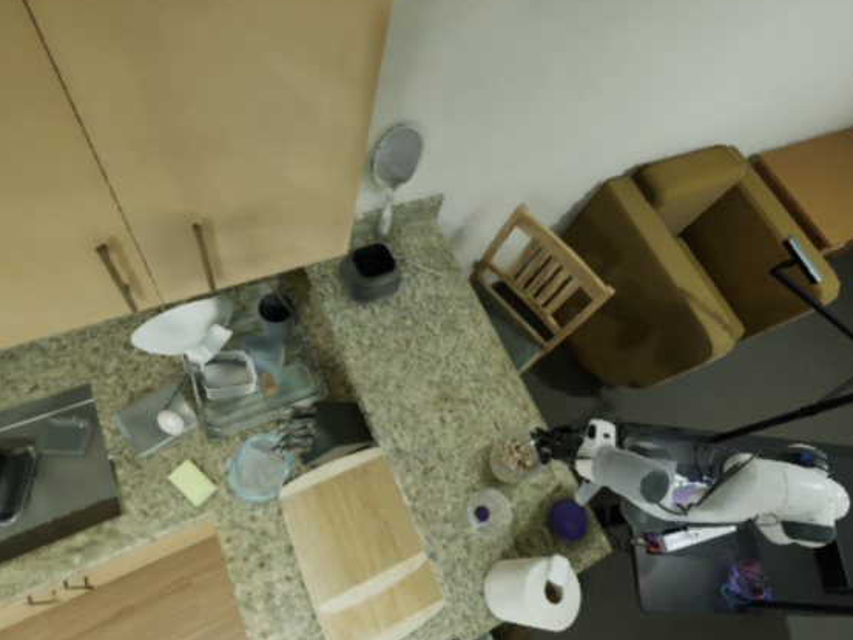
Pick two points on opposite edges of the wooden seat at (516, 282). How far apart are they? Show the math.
True size ≈ 44.9 cm
Edges: (485, 251), (568, 334)
Apparent size = √((568 − 485)² + (334 − 251)²) = 117 px
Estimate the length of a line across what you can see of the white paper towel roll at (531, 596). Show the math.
True size ≈ 15.3 cm
Edges: (526, 625), (539, 556)
Apparent size = √((539 − 526)² + (625 − 556)²) = 70 px
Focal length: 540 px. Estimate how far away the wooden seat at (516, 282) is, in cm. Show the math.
Distance = focal length × true size / apparent size = 540 × 44.9 / 117 = 207.2 cm
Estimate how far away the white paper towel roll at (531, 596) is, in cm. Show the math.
Distance = focal length × true size / apparent size = 540 × 15.3 / 70 = 118.0 cm
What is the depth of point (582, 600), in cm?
237.2
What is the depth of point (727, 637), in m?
2.45
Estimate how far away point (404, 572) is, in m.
1.47
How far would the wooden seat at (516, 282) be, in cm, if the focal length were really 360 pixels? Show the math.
Distance = focal length × true size / apparent size = 360 × 44.9 / 117 = 138.2 cm
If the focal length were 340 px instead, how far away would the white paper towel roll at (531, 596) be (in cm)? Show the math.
Distance = focal length × true size / apparent size = 340 × 15.3 / 70 = 74.3 cm
